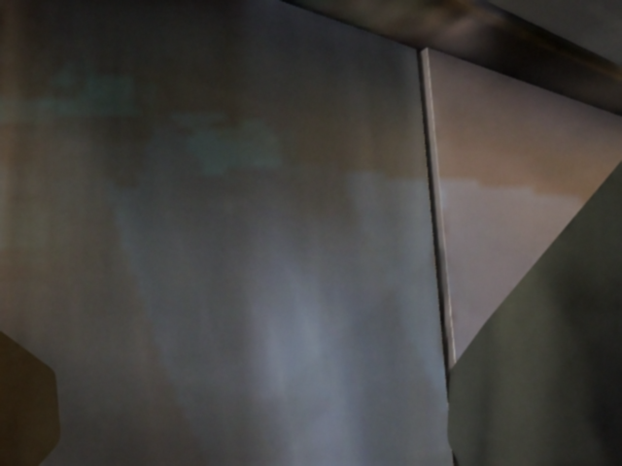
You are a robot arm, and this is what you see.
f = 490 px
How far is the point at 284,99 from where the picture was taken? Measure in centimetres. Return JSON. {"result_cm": 17.5}
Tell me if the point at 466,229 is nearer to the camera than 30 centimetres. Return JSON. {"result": true}
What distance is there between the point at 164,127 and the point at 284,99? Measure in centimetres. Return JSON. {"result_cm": 4.6}
